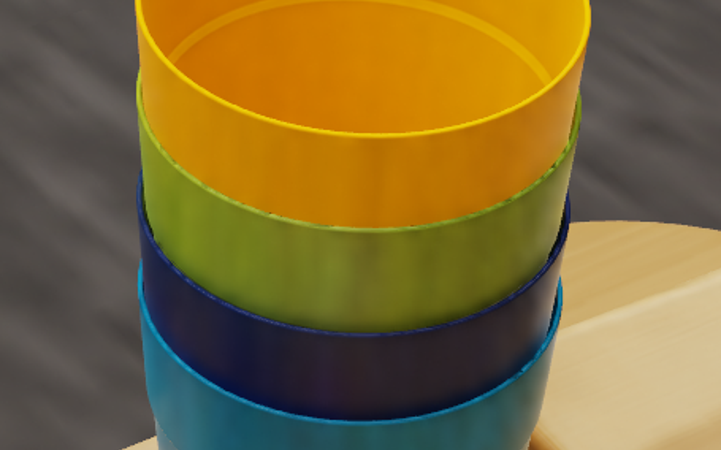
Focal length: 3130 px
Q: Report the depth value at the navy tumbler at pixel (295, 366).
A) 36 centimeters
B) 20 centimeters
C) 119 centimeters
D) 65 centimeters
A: D
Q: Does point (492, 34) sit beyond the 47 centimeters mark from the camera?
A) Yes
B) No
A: A
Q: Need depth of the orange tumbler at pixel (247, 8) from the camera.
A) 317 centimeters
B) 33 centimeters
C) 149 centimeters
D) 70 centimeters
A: D
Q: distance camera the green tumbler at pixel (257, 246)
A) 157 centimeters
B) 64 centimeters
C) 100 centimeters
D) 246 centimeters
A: B
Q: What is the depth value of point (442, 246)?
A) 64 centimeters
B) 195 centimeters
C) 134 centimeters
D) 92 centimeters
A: A
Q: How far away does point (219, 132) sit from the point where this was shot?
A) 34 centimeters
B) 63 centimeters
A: B
